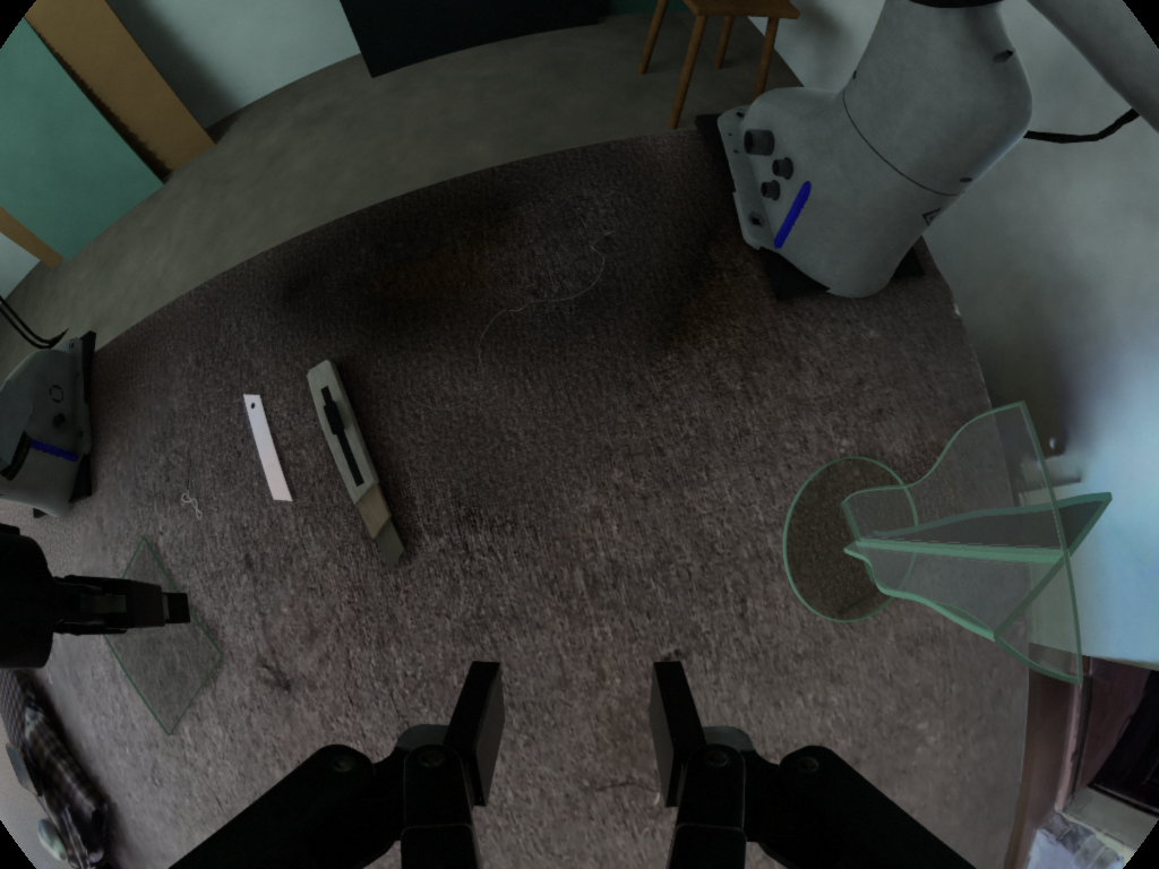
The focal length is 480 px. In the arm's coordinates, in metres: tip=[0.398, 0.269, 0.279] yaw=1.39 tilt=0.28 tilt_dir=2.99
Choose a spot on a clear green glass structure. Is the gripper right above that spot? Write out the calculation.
Clear green glass structure: at (952, 557)
Going straight down, the gripper lands at: (580, 581)
Error right in the picture ~ 0.204 m
Error up in the picture ~ 0.018 m
Picture right, in the arm's axes = (cos(yaw), sin(yaw)) = (cos(1.39), sin(1.39)) = (0.180, 0.984)
Picture up, in the arm's axes = (-sin(yaw), cos(yaw)) = (-0.984, 0.180)
Move = error right * picture right + error up * picture up = 0.204 * (0.180, 0.984) + 0.018 * (-0.984, 0.180) = (0.019, 0.204) m
Target = tip + move = (0.398, 0.269) + (0.019, 0.204) = (0.417, 0.473) m
Length of the move = sqrt(0.019**2 + 0.204**2) = 0.205 m
Lined up (within 0.02 m)? 0.205 >= 0.02, so no
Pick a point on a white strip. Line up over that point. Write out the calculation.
White strip: at (273, 476)
Going straight down, the gripper lands at: (580, 581)
Error right in the picture ~ -0.252 m
Error up in the picture ~ 0.068 m
Picture right, in the arm's axes = (cos(yaw), sin(yaw)) = (cos(1.39), sin(1.39)) = (0.180, 0.984)
Picture up, in the arm's axes = (-sin(yaw), cos(yaw)) = (-0.984, 0.180)
Move = error right * picture right + error up * picture up = -0.252 * (0.180, 0.984) + 0.068 * (-0.984, 0.180) = (-0.112, -0.236) m
Target = tip + move = (0.398, 0.269) + (-0.112, -0.236) = (0.286, 0.033) m
Length of the move = sqrt((-0.112)**2 + (-0.236)**2) = 0.261 m
Lined up already (within 0.02 m)? 0.261 >= 0.02, so no
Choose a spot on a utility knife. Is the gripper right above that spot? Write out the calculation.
Utility knife: at (332, 390)
Going straight down, the gripper lands at: (580, 581)
Error right in the picture ~ -0.194 m
Error up in the picture ~ 0.136 m
Picture right, in the arm's axes = (cos(yaw), sin(yaw)) = (cos(1.39), sin(1.39)) = (0.180, 0.984)
Picture up, in the arm's axes = (-sin(yaw), cos(yaw)) = (-0.984, 0.180)
Move = error right * picture right + error up * picture up = -0.194 * (0.180, 0.984) + 0.136 * (-0.984, 0.180) = (-0.169, -0.166) m
Target = tip + move = (0.398, 0.269) + (-0.169, -0.166) = (0.229, 0.103) m
Length of the move = sqrt((-0.169)**2 + (-0.166)**2) = 0.237 m
Lined up (within 0.02 m)? 0.237 >= 0.02, so no
